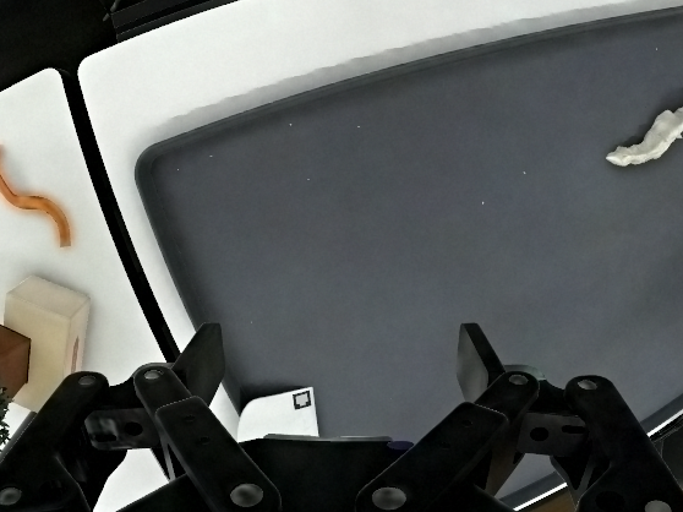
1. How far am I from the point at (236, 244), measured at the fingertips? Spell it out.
two hundred ninety-two millimetres
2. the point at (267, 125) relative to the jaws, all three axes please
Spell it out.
left seventy-seven millimetres, up seventy millimetres, forward two hundred seventy-five millimetres
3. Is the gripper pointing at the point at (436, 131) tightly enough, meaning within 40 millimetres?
no
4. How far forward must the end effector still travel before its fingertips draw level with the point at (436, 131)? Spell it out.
three hundred three millimetres
